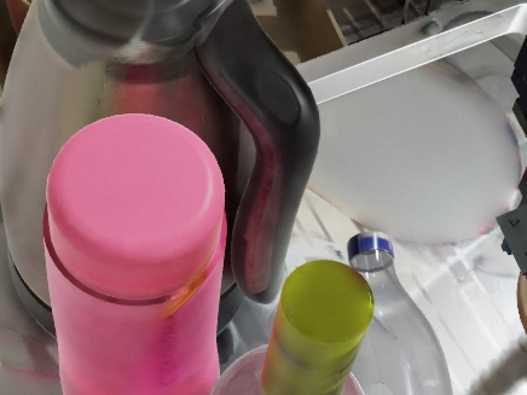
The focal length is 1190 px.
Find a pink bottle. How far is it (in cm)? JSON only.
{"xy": [132, 349], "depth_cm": 48.6}
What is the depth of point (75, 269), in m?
0.451
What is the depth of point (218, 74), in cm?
53.4
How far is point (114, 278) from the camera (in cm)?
44.1
